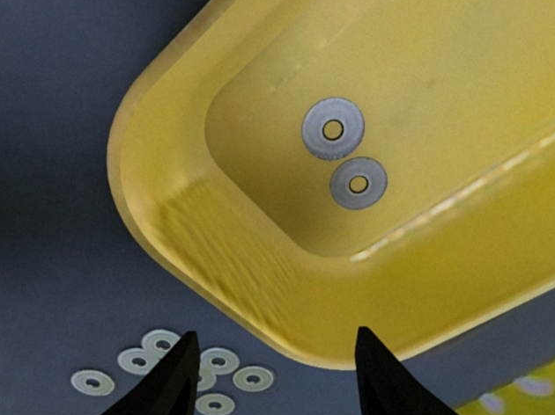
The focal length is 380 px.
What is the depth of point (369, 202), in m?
0.206
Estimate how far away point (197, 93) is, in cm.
17.1
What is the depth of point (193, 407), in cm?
12.1
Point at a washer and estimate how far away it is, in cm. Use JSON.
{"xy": [81, 377], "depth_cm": 28.7}
